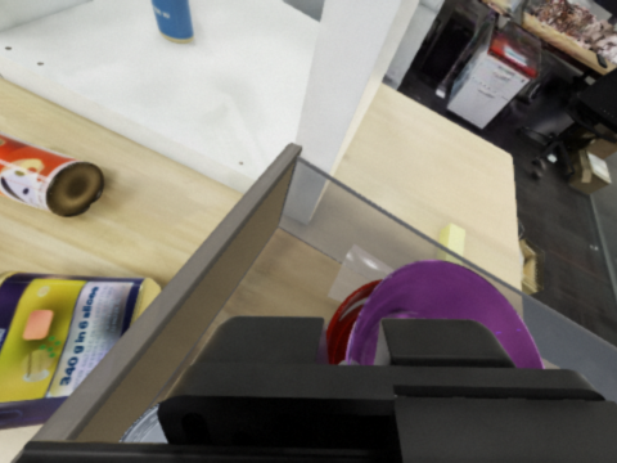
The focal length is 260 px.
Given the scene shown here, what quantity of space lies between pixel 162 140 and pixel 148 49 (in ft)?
0.462

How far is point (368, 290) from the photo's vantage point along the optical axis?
247 millimetres

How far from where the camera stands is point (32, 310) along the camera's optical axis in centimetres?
19.5

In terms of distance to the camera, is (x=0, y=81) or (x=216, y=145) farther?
(x=0, y=81)

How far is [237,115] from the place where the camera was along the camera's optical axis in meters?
0.332

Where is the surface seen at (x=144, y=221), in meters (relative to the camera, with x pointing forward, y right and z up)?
(0.292, -0.162, 0.011)

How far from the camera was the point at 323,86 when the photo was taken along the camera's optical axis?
17.2cm

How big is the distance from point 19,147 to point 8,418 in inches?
8.14

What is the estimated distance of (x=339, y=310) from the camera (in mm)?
226

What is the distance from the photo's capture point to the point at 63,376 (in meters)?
0.184

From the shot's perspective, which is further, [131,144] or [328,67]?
[131,144]

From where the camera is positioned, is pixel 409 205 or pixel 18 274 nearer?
pixel 18 274

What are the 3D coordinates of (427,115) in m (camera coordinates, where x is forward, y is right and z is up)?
(0.497, 0.254, 0.243)

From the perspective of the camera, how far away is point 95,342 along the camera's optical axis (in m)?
0.194

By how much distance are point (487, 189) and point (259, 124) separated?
1.356 ft

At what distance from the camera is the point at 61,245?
0.269 m

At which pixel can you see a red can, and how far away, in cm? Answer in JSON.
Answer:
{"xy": [18, 174], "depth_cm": 24.4}

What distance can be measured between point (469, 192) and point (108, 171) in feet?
1.686
